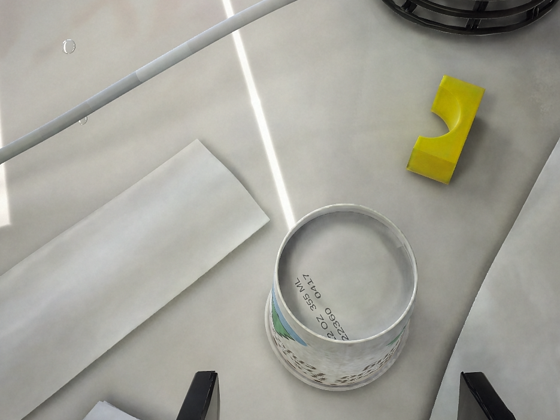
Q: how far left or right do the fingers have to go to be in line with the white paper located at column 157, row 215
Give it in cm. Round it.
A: 11 to the left
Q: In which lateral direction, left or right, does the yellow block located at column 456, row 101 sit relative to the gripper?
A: right
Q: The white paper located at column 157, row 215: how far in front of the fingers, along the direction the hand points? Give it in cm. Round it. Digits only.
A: 17
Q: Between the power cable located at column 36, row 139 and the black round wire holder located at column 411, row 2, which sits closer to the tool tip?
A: power cable
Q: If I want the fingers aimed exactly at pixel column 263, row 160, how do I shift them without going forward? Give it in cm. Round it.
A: 4 to the left; 5 up
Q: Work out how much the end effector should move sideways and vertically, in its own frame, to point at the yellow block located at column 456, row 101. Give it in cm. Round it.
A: 9 to the right; 9 up
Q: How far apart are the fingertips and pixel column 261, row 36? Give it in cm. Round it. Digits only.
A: 30
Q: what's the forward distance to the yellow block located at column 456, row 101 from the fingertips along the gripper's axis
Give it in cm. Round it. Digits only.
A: 19
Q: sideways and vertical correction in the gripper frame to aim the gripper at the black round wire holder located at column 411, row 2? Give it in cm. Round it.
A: 7 to the right; 17 up
